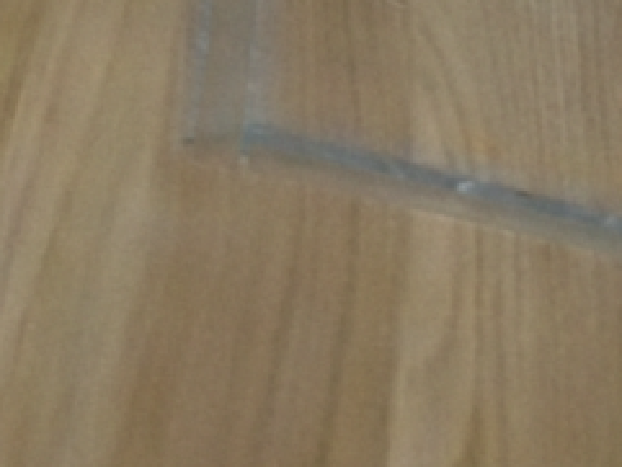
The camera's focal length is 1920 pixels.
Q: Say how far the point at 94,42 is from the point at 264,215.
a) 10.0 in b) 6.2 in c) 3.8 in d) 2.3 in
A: c
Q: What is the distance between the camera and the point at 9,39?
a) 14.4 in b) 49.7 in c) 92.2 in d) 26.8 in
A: d
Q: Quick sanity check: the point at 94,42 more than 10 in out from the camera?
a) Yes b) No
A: a
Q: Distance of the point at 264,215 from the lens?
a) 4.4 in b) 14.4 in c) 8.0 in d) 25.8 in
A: d
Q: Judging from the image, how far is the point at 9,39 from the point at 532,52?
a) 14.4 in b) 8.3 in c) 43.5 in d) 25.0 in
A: b
